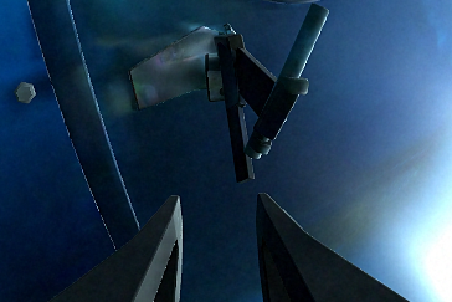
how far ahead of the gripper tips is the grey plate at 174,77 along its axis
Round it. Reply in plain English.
Approximately 4 inches.
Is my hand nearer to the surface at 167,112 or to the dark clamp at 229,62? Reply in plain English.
The closer one is the dark clamp at 229,62.
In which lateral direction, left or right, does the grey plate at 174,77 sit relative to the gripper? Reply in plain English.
Left, that's it.
